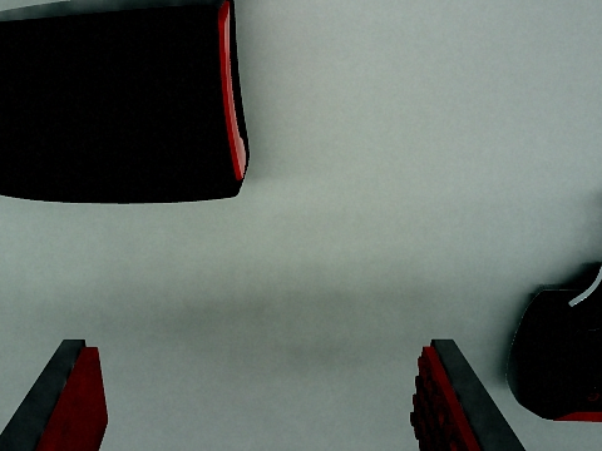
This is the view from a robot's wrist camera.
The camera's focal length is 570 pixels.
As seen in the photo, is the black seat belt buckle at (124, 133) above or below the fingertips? Above.
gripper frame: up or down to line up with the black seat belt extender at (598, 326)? Down.
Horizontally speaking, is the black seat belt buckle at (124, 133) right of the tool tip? No.
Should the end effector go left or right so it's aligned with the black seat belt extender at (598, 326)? Right.
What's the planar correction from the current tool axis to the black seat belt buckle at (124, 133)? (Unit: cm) Left 3.2 cm, up 4.8 cm.
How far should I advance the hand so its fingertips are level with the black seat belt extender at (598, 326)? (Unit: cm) Around 4.6 cm.
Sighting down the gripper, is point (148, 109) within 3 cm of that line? No.
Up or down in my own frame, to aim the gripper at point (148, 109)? Up.
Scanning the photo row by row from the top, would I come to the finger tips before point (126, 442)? Yes.
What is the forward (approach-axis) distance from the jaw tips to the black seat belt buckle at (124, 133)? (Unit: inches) Around 1.1 in.
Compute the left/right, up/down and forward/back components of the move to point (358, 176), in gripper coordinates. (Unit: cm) Right 3.1 cm, up 2.4 cm, forward 6.4 cm.
